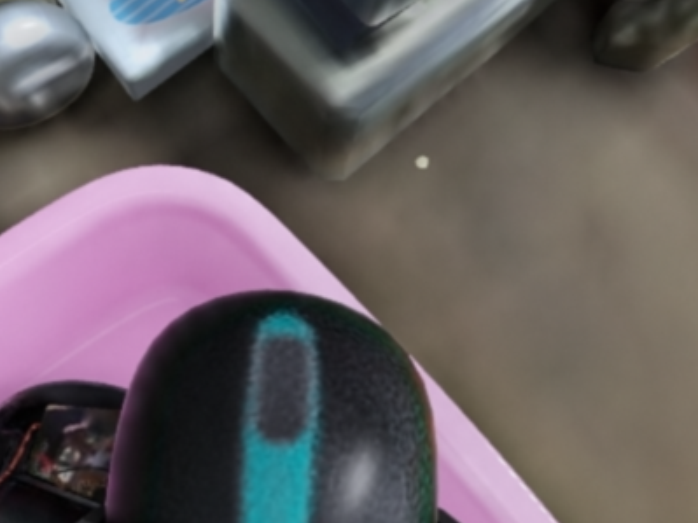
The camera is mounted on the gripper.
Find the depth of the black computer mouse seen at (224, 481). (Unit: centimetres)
about 8.0 centimetres
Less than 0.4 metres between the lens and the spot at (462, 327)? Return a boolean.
true
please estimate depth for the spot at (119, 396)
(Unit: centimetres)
about 17.3 centimetres
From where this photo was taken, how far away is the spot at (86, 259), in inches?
about 6.6 inches
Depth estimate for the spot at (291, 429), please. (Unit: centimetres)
about 8.4 centimetres
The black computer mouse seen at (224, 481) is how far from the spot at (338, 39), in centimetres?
about 13.0 centimetres
